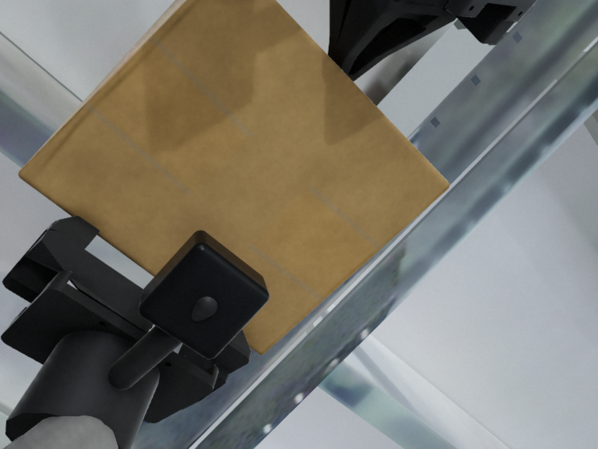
Measured from the camera, the spot at pixel (138, 230) is 26.3 cm away.
Measured from the camera, the spot at pixel (338, 195) is 27.5 cm away.
Measured from the camera, the spot at pixel (415, 151) is 27.3 cm away.
Measured from the camera, the spot at pixel (211, 96) is 24.0 cm away.
Measured from the camera, the spot at pixel (209, 209) is 26.5 cm away.
Measured from the camera, the spot at pixel (131, 288) is 24.7 cm away.
Relative to the camera, the spot at pixel (307, 75) sits at a depth of 24.4 cm.
